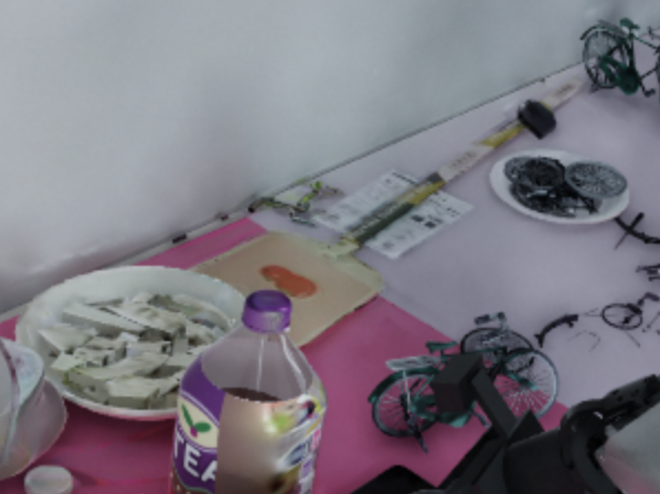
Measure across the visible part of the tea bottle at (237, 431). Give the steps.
Real size ≈ 10.6 cm
Opposite edges: (175, 420), (318, 447)
Size in the image = √((318 - 175)² + (447 - 420)²) = 146 px
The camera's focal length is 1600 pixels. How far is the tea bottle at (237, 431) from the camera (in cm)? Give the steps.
Distance = focal length × real size / size in the image = 1600 × 10.6 / 146 = 116.2 cm
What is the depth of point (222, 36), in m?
1.44
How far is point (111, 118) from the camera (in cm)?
138.9
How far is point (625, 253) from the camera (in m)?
1.62
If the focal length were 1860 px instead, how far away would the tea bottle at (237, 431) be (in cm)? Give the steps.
Distance = focal length × real size / size in the image = 1860 × 10.6 / 146 = 135.0 cm
